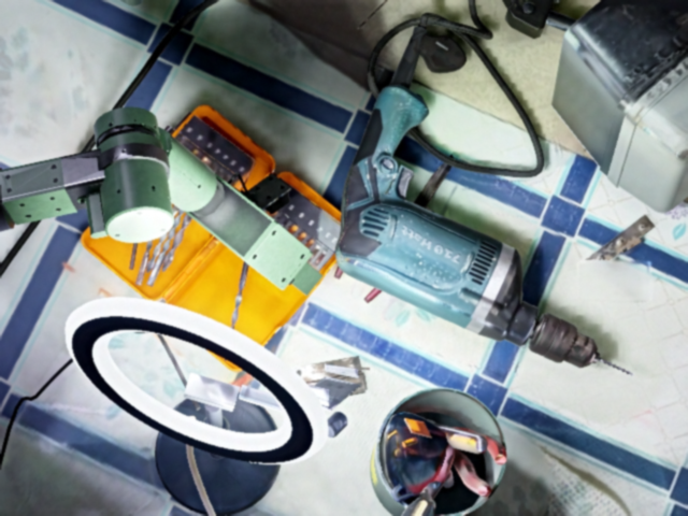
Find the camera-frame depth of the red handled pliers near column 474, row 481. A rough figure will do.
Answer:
1.6 meters.
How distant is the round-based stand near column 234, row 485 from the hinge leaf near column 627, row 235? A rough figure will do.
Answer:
0.5 meters.
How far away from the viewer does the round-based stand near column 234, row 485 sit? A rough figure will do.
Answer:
1.7 meters.
